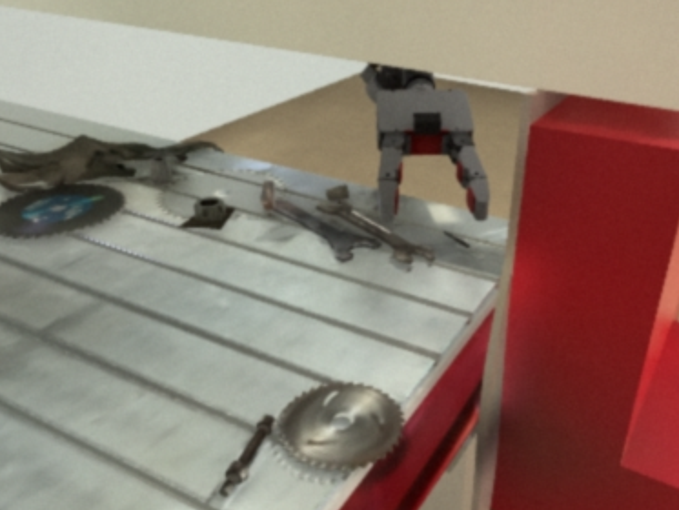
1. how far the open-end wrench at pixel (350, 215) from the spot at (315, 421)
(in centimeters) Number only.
42.2
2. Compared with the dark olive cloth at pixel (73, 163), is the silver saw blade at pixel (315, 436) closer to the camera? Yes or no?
yes
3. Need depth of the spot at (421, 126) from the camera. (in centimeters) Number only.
99.0
